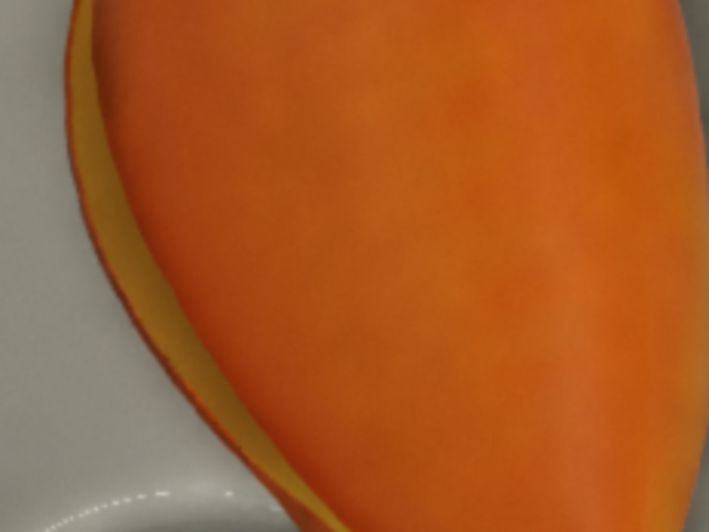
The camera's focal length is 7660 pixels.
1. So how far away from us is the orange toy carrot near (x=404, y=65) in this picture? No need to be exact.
Approximately 21 inches
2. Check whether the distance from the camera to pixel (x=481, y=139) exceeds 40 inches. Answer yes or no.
No
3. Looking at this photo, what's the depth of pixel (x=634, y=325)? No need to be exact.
Approximately 20 inches
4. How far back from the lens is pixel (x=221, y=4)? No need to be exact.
Approximately 21 inches
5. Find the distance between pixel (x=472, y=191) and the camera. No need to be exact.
Approximately 20 inches
